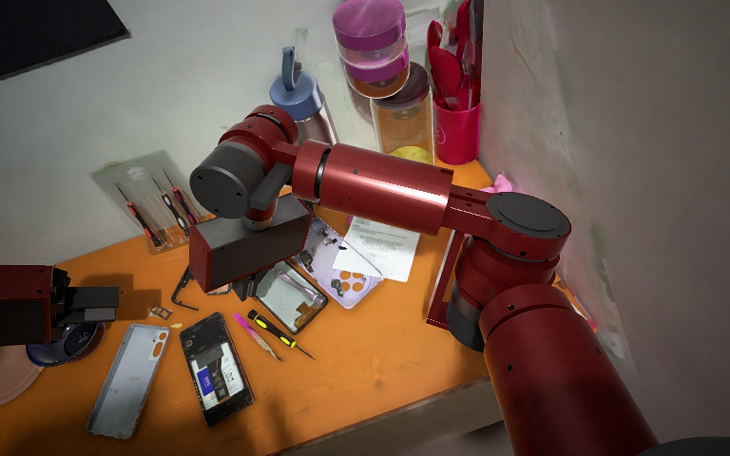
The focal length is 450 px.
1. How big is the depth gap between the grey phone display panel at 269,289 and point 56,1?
It's 0.247 metres farther away.
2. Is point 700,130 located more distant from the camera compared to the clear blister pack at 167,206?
no
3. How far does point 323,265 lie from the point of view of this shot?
Approximately 0.756 metres.
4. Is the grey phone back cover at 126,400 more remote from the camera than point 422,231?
yes
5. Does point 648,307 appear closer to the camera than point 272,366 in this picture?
yes
